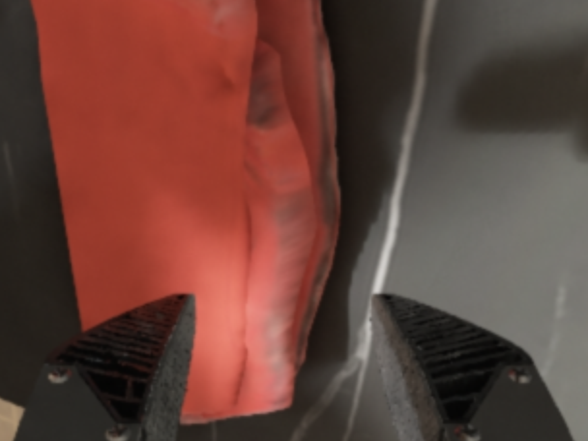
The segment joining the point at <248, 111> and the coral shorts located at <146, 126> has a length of 4.9 centimeters.
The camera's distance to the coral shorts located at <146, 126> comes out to 27.4 centimeters.
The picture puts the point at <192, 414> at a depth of 34.8 centimeters.
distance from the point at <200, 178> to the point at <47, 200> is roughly 12.6 centimeters
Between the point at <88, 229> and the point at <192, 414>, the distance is 10.7 centimeters.
